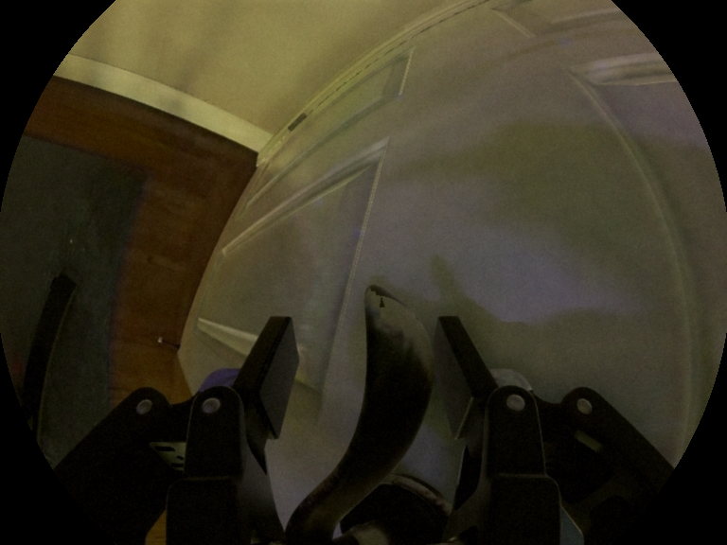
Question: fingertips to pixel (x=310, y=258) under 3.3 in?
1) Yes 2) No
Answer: 2) No

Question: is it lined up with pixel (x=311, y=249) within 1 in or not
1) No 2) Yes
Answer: 1) No

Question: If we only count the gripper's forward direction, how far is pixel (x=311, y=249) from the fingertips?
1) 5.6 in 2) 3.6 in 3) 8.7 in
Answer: 1) 5.6 in

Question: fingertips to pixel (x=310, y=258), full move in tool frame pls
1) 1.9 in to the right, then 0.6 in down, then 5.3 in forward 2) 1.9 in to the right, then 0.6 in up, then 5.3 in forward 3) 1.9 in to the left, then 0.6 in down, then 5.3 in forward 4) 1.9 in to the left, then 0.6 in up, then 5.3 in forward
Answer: 3) 1.9 in to the left, then 0.6 in down, then 5.3 in forward

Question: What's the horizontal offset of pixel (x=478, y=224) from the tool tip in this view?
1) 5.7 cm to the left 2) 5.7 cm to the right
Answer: 2) 5.7 cm to the right

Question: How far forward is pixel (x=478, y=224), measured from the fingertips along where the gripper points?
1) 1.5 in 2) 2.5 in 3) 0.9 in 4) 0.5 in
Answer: 1) 1.5 in

